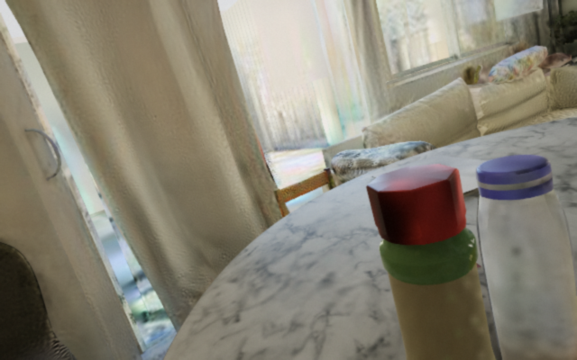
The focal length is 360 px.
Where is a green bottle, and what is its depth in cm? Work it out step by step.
Position in the image: (442, 311)
Edges: (395, 307), (481, 292)
Span in pixels = √((481 - 395)² + (307 - 292)²) = 87 px
True span ≈ 2.2 cm
Distance = focal length · true span / span in pixels = 360 · 2.2 / 87 = 9.1 cm
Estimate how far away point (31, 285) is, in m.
1.109
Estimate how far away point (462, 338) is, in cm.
9.4
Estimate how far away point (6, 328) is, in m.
1.076
